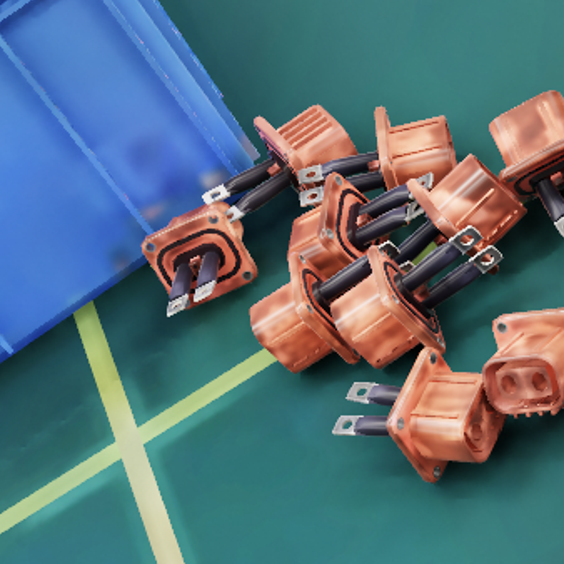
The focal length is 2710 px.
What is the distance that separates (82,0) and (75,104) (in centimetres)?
4.9

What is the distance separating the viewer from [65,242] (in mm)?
1179

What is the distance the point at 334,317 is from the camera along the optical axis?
3.491ft

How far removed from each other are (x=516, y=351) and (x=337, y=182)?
156 millimetres

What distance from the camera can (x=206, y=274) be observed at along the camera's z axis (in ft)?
3.70

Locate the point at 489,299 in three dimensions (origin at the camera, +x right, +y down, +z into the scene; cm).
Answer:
(8.3, 0.7, 107.6)

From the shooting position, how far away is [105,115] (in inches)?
45.32

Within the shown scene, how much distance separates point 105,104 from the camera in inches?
45.20

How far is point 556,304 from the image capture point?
105.5 cm

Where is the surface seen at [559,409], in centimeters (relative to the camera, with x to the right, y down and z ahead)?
(10.2, 4.7, 99.4)

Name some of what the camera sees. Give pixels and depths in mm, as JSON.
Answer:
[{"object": "connector", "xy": [292, 149], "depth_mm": 1142}]

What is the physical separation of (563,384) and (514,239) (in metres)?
0.12

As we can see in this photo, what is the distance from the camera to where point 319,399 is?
108.7 centimetres

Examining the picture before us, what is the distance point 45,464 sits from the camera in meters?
1.15
